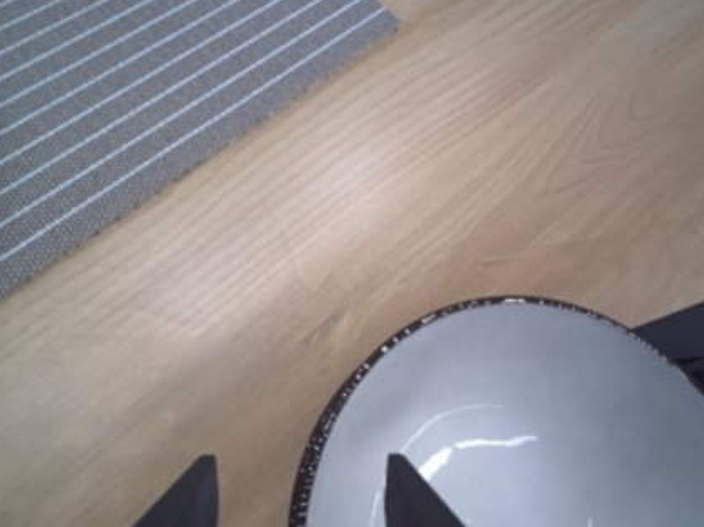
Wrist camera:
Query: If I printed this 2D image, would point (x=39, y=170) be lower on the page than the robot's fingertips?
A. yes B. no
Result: B
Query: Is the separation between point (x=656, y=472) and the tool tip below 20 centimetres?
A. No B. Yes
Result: B
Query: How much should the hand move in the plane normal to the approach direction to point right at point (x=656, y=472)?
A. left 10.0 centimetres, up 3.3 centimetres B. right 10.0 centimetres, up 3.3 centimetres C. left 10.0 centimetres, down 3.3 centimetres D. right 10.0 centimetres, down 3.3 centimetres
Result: D
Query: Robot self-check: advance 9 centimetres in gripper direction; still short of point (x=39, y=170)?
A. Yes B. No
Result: A
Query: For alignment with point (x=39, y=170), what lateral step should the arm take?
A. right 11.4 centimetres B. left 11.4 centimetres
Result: B
